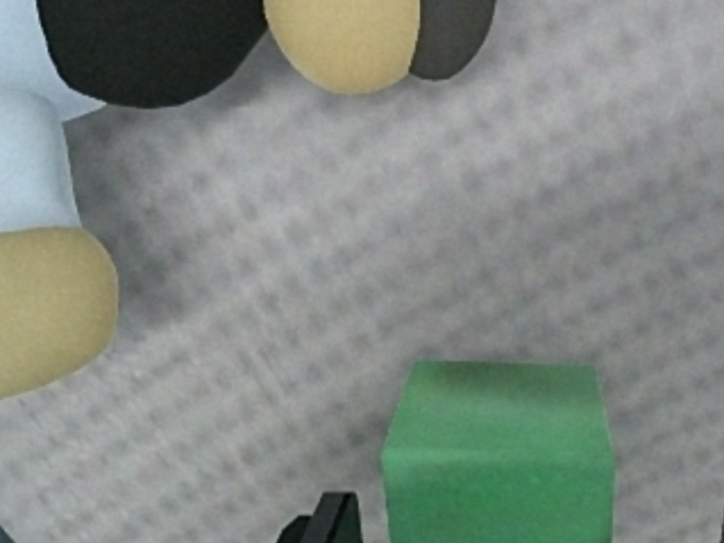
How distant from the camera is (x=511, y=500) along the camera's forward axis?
14.8 centimetres

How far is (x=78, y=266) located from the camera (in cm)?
15.2

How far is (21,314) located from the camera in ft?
0.480

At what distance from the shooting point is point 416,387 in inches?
7.06

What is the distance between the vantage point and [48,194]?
0.151 meters

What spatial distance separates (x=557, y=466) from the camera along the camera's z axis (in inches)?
5.66

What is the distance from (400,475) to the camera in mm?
152

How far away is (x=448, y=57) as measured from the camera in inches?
5.62
